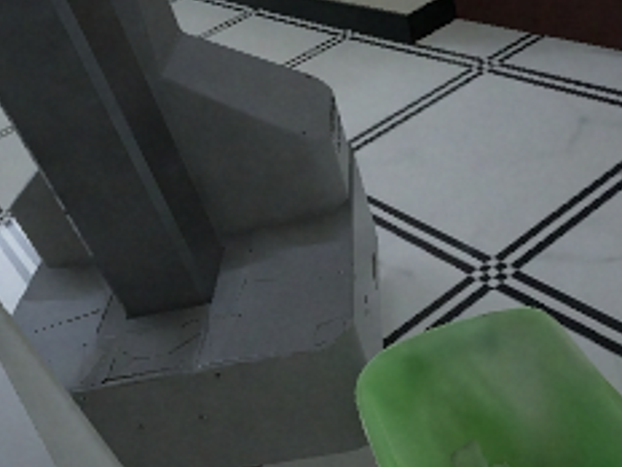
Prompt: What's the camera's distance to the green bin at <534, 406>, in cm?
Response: 82.9 cm

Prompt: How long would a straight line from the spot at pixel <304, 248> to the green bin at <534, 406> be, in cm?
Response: 36.5 cm

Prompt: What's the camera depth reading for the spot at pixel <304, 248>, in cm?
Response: 98.3 cm

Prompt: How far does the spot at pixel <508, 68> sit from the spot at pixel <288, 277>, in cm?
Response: 113.7 cm

